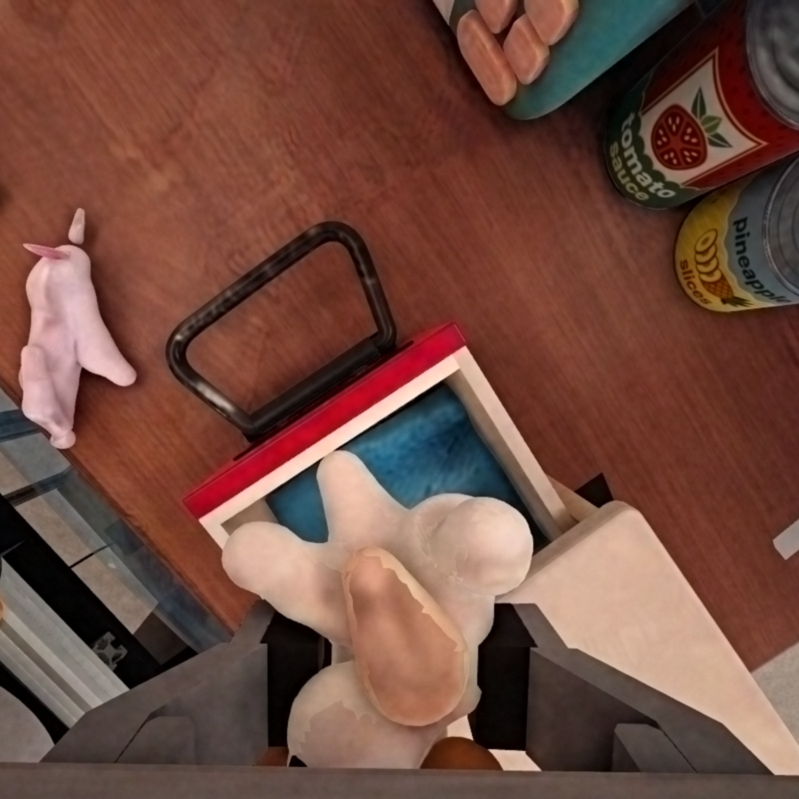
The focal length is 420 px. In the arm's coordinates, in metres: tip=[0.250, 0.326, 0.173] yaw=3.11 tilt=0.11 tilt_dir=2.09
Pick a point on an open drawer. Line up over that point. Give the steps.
Open drawer: pixel (221, 507)
Going straight down, the gripper lands at: (376, 478)
Offset right in the picture ≈ -0.056 m
Offset up in the picture ≈ 0.002 m
Picture right, in the arm's axes = (cos(yaw), sin(yaw)) = (cos(3.11), sin(3.11)) = (-1.000, 0.032)
Picture up, in the arm's axes = (-sin(yaw), cos(yaw)) = (-0.032, -1.000)
Move = offset right × picture right + offset up × picture up = -0.056 × (-1.000, 0.032) + 0.002 × (-0.032, -1.000) = (0.056, -0.004) m
Goal = tip + move = (0.250, 0.326) + (0.056, -0.004) = (0.306, 0.322) m
Distance to move = √(0.056² + (-0.004)²) = 0.056 m
Lined up already (within 0.02 m)? 0.056 ≥ 0.02, so no
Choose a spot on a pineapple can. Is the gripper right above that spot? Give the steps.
Pineapple can: pixel (779, 249)
Going straight down, the gripper lands at: (376, 478)
Offset right in the picture ≈ 0.167 m
Offset up in the picture ≈ 0.100 m
Picture right, in the arm's axes = (cos(yaw), sin(yaw)) = (cos(3.11), sin(3.11)) = (-1.000, 0.032)
Picture up, in the arm's axes = (-sin(yaw), cos(yaw)) = (-0.032, -1.000)
Move = offset right × picture right + offset up × picture up = 0.167 × (-1.000, 0.032) + 0.100 × (-0.032, -1.000) = (-0.170, -0.095) m
Goal = tip + move = (0.250, 0.326) + (-0.170, -0.095) = (0.080, 0.231) m
Distance to move = √((-0.170)² + (-0.095)²) = 0.195 m
Lined up (within 0.02 m)? 0.195 ≥ 0.02, so no
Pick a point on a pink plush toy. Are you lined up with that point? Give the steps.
Pink plush toy: pixel (50, 357)
Going straight down, the gripper lands at: (376, 478)
Offset right in the picture ≈ -0.153 m
Offset up in the picture ≈ 0.053 m
Picture right, in the arm's axes = (cos(yaw), sin(yaw)) = (cos(3.11), sin(3.11)) = (-1.000, 0.032)
Picture up, in the arm's axes = (-sin(yaw), cos(yaw)) = (-0.032, -1.000)
Move = offset right × picture right + offset up × picture up = -0.153 × (-1.000, 0.032) + 0.053 × (-0.032, -1.000) = (0.151, -0.058) m
Goal = tip + move = (0.250, 0.326) + (0.151, -0.058) = (0.401, 0.268) m
Distance to move = √(0.151² + (-0.058)²) = 0.162 m
Lined up (within 0.02 m)? 0.162 ≥ 0.02, so no
